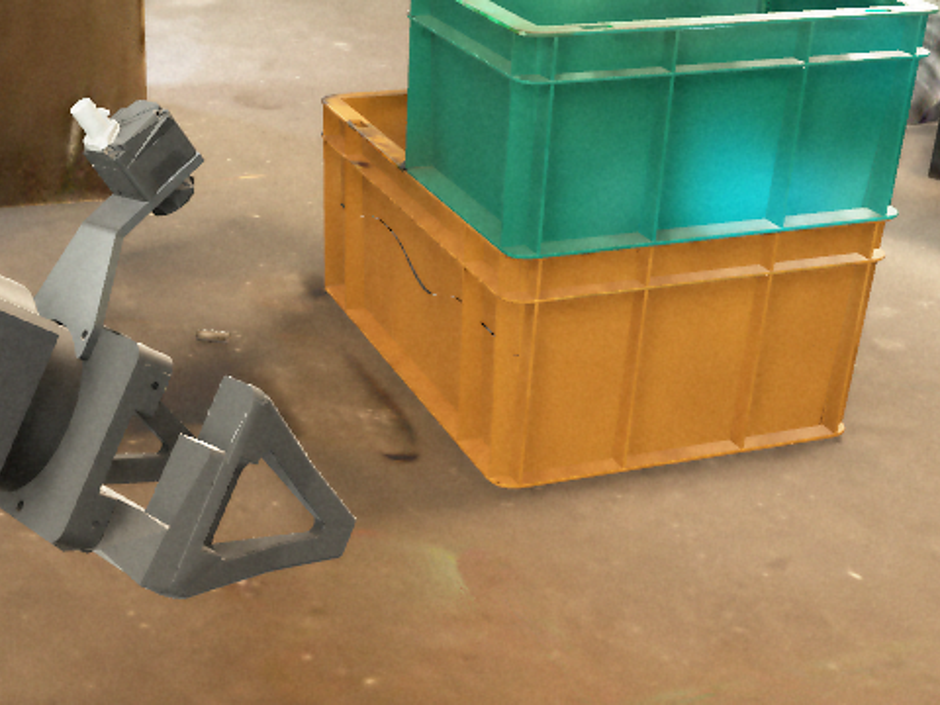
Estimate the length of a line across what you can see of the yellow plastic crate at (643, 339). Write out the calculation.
True size: about 47.3 cm
Edges: (325, 253), (847, 394)
Size in the image = sqrt((847 - 325)^2 + (394 - 253)^2) = 541 px
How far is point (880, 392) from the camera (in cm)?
121.2
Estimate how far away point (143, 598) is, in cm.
92.5
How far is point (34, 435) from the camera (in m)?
0.458
